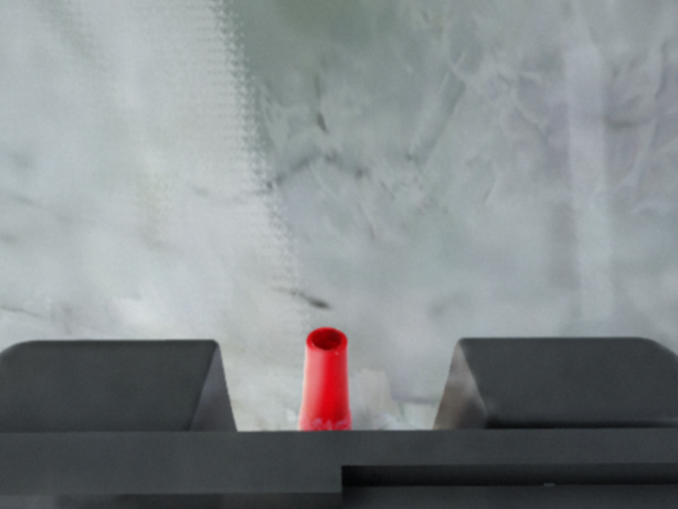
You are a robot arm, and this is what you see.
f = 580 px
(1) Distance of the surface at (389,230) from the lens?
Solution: 199 mm
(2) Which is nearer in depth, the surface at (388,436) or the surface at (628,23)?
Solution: the surface at (388,436)
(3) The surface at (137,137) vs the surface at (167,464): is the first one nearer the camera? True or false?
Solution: false
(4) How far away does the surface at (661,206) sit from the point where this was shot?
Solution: 184 mm
